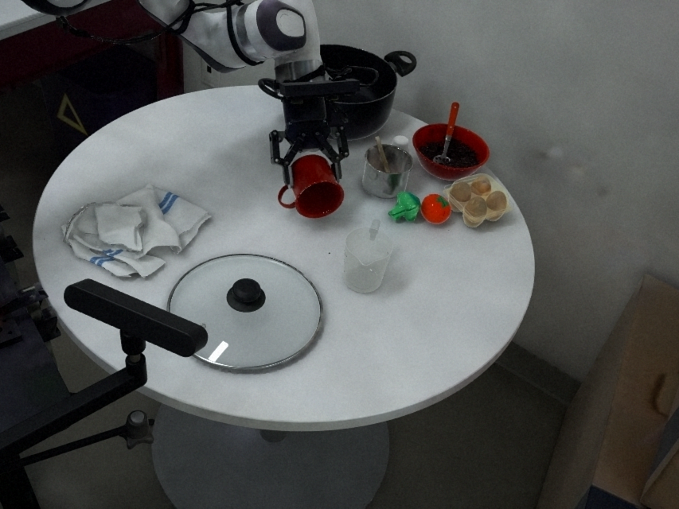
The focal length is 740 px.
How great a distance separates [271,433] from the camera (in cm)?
183.8

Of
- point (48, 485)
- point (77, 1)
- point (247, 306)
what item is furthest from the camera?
point (48, 485)

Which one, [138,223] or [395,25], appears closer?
[138,223]

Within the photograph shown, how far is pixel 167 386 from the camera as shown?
1088mm

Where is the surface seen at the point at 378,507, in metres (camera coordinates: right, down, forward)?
(0.095, 0.617, 1.805)

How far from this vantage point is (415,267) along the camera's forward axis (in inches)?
52.42

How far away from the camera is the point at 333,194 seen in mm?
1353

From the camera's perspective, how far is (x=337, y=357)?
1.162 meters

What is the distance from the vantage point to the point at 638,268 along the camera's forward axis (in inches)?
68.46

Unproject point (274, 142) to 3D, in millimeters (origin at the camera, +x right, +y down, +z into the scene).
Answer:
(-114, -196, 1308)

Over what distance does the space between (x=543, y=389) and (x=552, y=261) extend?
44.8 cm

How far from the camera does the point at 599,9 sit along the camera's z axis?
1.487m

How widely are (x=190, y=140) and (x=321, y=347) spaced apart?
23.16 inches

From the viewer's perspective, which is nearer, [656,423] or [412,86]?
[656,423]

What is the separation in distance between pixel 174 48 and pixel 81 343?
4.544 ft

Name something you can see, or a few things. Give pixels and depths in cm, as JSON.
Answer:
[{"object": "glass pot lid", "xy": [286, 314], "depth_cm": 117.8}, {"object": "white tea towel", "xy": [140, 231], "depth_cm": 129.6}, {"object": "red mug", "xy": [309, 172], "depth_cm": 130.6}, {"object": "green toy vegetable", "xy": [407, 209], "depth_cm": 139.3}, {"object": "clear plastic measuring jug", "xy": [368, 273], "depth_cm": 122.8}, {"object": "red bowl", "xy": [458, 133], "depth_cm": 158.4}]

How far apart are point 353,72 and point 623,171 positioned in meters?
0.650

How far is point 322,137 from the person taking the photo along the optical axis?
132.7 centimetres
